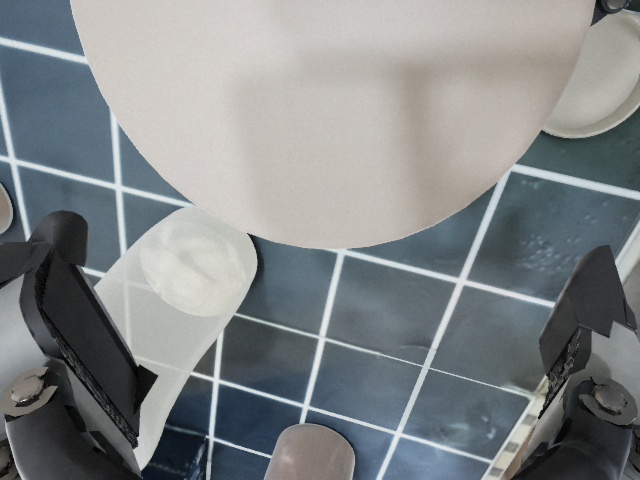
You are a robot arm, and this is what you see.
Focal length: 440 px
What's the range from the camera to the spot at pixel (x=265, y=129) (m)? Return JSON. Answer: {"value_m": 0.098}
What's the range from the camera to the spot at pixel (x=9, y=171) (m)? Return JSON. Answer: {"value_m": 0.388}
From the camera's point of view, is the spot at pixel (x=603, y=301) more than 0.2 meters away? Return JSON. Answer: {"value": false}
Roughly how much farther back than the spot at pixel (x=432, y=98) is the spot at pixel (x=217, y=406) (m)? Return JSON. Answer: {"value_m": 0.397}
